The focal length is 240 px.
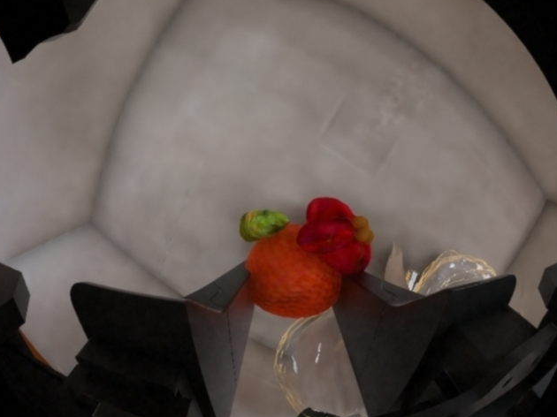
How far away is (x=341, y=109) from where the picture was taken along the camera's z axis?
105 mm

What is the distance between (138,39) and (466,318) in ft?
0.572

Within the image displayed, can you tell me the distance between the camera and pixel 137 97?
0.114 metres

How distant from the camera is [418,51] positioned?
90 mm

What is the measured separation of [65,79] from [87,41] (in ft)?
0.068

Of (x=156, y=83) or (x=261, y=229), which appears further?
(x=156, y=83)

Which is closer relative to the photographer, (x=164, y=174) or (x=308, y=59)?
(x=308, y=59)

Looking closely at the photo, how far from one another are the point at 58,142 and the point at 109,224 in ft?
0.249

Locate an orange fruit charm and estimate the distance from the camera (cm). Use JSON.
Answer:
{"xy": [324, 244], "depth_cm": 7.4}

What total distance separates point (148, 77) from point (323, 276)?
0.140 meters

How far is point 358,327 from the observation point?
71 mm

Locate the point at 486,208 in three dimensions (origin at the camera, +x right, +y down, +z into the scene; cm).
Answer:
(12.7, 0.1, 10.6)

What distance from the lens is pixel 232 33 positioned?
99 mm

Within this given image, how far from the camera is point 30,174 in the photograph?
71 mm

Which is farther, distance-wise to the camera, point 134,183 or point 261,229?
point 134,183

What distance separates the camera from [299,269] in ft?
0.250

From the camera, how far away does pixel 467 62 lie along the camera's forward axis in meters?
0.070

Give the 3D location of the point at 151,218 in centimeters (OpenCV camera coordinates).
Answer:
(-7.9, 0.7, 13.4)
